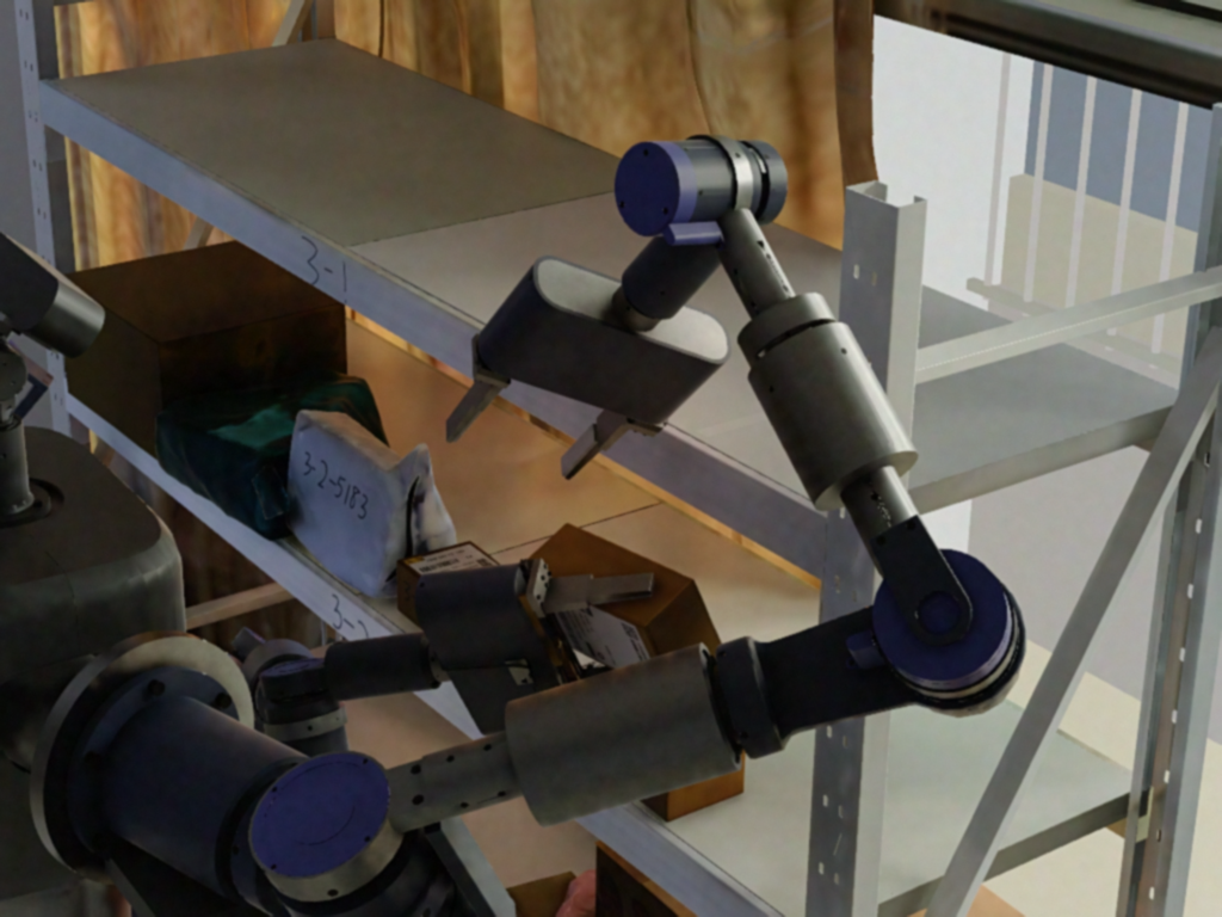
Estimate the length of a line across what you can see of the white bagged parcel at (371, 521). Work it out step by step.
Actual size ≈ 15.8 cm
Edges: (365, 593), (378, 439)
Size in the image = √((378 - 365)² + (593 - 439)²) = 155 px
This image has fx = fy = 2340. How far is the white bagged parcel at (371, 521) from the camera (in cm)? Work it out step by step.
Distance = focal length · actual size / size in the image = 2340 · 15.8 / 155 = 238.5 cm
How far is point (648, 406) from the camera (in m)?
1.679
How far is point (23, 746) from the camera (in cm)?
159.9
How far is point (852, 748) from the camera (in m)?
1.716
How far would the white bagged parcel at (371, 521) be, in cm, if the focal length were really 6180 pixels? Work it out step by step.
Distance = focal length · actual size / size in the image = 6180 · 15.8 / 155 = 630.0 cm
